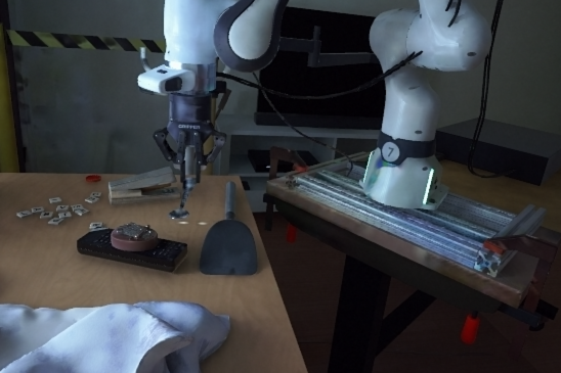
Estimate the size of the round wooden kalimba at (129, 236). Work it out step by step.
Physical span ~ 6.7 cm
Endpoints: (110, 236), (157, 236)
Apparent span = 157 - 110 = 47 px
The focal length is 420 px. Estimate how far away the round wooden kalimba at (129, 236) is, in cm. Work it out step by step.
Depth = focal length * physical span / apparent span = 420 * 6.7 / 47 = 59.9 cm
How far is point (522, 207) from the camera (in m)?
1.081
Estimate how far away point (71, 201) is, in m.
0.824
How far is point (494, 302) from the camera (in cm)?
75.6
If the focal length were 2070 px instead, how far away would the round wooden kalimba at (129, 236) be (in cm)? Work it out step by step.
Depth = focal length * physical span / apparent span = 2070 * 6.7 / 47 = 295.1 cm
